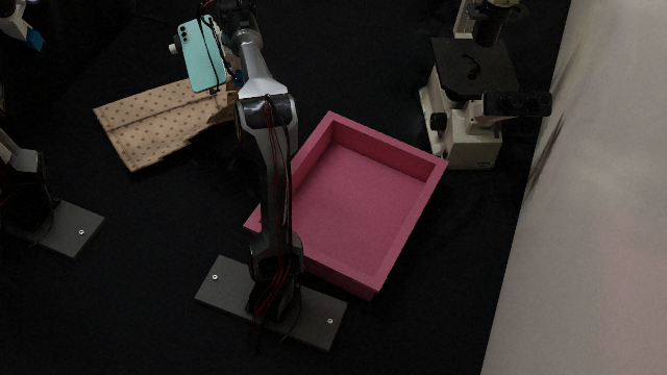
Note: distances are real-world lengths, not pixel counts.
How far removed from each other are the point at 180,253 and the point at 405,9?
3.319 ft

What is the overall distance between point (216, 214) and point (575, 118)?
29.82 inches

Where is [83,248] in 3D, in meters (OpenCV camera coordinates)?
(-0.503, 0.123, 1.389)

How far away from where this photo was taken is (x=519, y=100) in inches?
49.78

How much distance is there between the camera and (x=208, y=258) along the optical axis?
1405 mm

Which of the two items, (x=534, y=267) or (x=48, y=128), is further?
(x=48, y=128)

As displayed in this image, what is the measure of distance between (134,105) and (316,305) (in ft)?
2.221

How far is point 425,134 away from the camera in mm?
1680

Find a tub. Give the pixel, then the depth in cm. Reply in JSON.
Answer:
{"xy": [363, 217], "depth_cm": 150.2}

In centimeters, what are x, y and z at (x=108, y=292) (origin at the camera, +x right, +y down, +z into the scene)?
(-43.6, 20.3, 133.7)

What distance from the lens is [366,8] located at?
6.464 feet

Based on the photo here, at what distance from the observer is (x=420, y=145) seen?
165.7 cm

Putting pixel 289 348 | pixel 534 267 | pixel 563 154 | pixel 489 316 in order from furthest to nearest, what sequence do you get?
pixel 489 316, pixel 289 348, pixel 563 154, pixel 534 267

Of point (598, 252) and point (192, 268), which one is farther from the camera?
point (192, 268)

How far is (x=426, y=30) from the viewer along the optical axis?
1934mm

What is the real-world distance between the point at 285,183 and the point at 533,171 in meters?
0.685

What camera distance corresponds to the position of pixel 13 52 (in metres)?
1.432

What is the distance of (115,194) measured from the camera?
1.484 m
